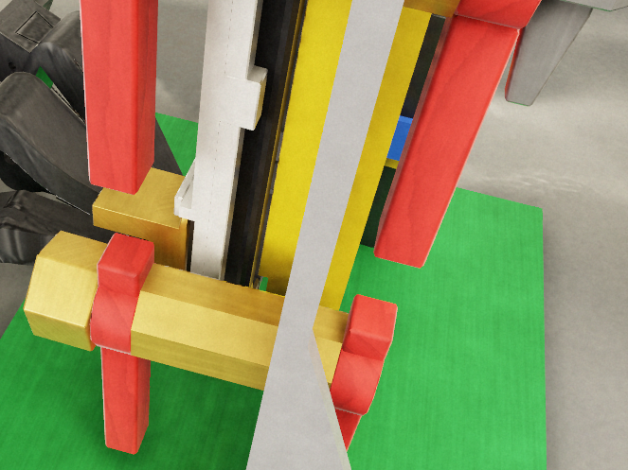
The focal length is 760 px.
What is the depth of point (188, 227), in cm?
16.7
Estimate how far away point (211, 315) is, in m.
0.15
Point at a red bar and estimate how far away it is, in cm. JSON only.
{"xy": [124, 143], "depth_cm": 12.6}
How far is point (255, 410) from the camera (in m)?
0.23
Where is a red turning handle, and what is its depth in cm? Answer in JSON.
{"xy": [376, 318], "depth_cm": 15.0}
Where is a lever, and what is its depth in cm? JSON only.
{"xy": [484, 14], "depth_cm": 9.6}
